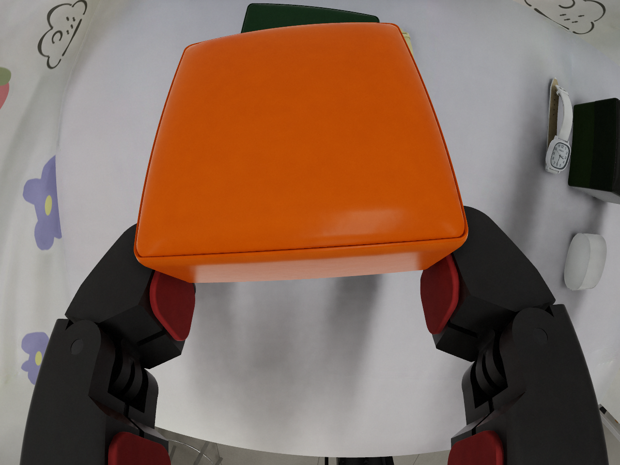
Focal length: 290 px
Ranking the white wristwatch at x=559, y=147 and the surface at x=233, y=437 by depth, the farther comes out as the surface at x=233, y=437.
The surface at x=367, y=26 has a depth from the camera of 9.6 cm.
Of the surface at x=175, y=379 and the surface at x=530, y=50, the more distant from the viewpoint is the surface at x=175, y=379.
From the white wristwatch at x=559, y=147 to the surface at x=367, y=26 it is 27.7 cm.
